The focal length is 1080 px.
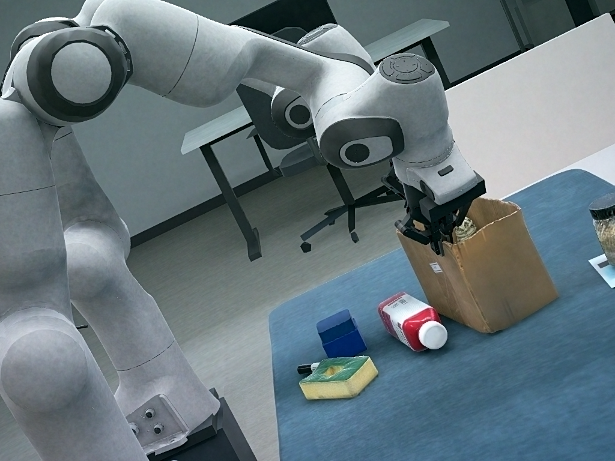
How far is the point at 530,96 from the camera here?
130.98 inches

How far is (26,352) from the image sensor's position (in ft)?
3.807

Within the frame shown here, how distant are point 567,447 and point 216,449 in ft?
2.358

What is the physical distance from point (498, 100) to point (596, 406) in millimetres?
2142

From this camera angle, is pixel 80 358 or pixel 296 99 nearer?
pixel 80 358

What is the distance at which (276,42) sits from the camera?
143.6cm

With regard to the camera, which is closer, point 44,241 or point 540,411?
point 44,241

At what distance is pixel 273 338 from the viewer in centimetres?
208.1

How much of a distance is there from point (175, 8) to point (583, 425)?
69.3 centimetres

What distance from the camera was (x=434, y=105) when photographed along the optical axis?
139.5 cm

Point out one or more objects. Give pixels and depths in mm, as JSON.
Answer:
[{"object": "blue block", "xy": [343, 343], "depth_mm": 1793}]

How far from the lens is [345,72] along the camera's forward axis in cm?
146.2

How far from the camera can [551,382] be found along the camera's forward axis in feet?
4.581

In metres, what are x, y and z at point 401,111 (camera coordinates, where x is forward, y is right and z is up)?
(1.390, 0.121, 0.153)

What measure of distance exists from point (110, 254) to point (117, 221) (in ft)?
0.389

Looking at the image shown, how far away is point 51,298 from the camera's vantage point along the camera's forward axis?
50.98 inches

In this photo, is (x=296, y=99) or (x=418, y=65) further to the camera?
(x=296, y=99)

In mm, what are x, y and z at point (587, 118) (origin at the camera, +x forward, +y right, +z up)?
(3330, 863, 346)
